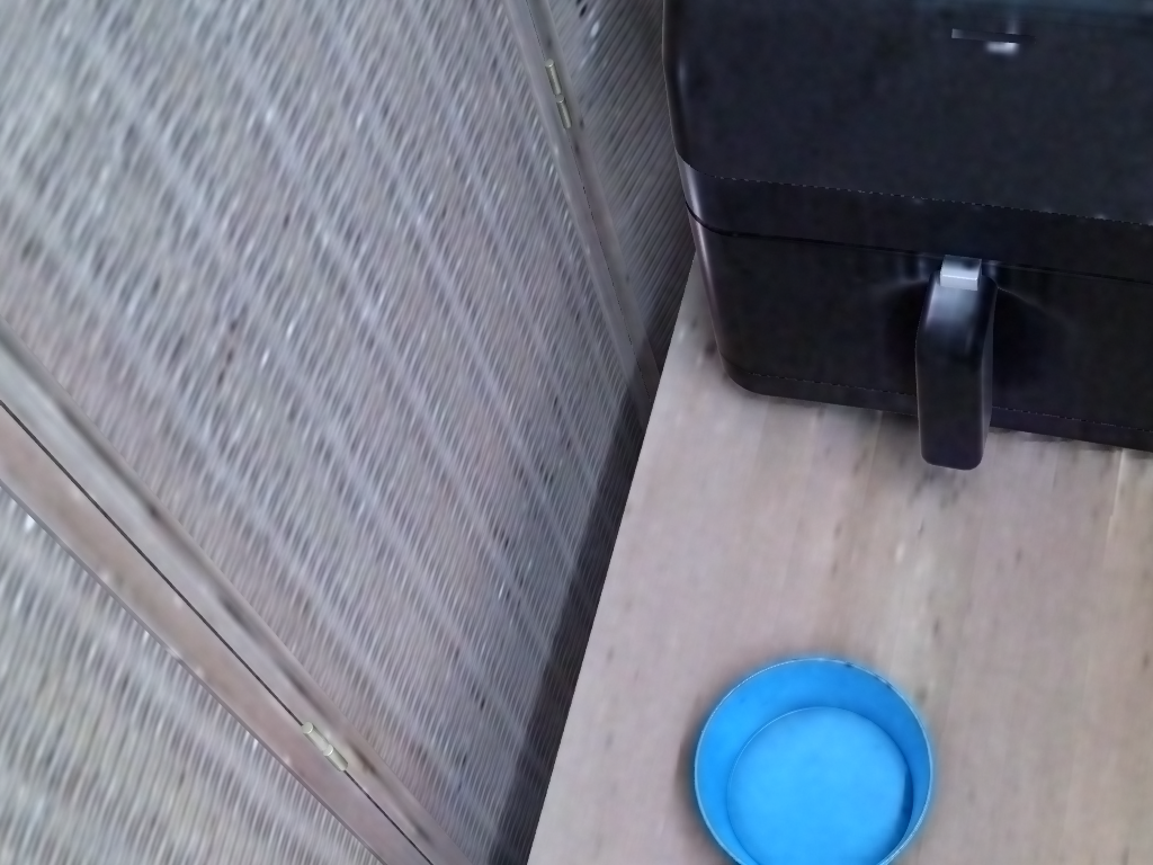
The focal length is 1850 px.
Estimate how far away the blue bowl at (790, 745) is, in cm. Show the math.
Physical size ~ 11.8 cm
Edges: (695, 761), (932, 761)
Size in the image = 932 - 695 = 237 px
Distance from the camera = focal length * physical size / size in the image = 1850 * 11.8 / 237 = 92.1 cm
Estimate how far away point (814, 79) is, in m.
0.833
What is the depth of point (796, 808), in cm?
95.6
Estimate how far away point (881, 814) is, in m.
0.945
